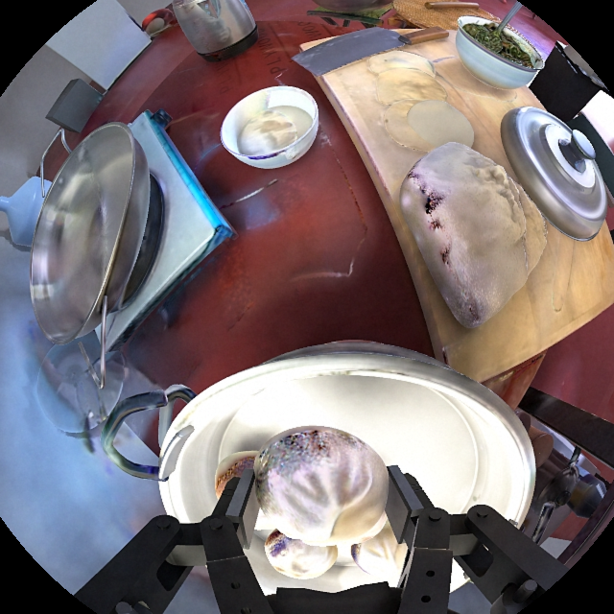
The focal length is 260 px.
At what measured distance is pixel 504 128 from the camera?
22.3cm

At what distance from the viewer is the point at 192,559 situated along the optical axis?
52 mm

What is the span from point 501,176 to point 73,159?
0.575m

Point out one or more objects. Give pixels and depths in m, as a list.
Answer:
- cleaver [336,51]: 0.273 m
- dough wrapper [435,117]: 0.245 m
- pot lid [529,136]: 0.202 m
- silver metal pan [67,262]: 0.290 m

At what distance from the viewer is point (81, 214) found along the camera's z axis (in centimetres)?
29.0

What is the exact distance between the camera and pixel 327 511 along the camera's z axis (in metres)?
0.074

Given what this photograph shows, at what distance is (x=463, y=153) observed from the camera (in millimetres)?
190

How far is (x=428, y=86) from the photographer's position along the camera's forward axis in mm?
249

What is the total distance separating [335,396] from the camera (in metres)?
0.169

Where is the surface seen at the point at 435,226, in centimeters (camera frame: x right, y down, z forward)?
(11.7, -7.3, 20.6)

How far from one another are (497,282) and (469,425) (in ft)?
0.426

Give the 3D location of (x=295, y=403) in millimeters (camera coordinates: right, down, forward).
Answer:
(-9, 69, 175)

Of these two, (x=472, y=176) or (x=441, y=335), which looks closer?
(x=472, y=176)

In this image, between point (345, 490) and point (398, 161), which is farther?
point (398, 161)

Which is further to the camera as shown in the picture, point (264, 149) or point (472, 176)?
point (264, 149)

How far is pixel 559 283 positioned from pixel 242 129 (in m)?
0.488

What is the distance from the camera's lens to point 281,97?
0.902 feet

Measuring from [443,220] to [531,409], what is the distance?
0.963ft
